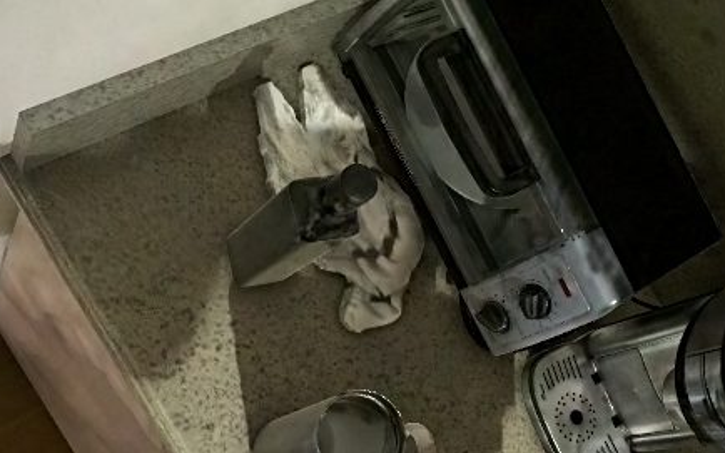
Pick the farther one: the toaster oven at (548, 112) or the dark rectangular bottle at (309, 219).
Looks like the toaster oven.

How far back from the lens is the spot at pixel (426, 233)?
Estimated at 1067 mm.

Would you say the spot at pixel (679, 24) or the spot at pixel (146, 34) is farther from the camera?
the spot at pixel (679, 24)

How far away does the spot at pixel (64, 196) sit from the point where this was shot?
Around 922 mm.

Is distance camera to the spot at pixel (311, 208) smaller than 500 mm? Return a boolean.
false

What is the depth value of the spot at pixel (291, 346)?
It's about 967 mm away.

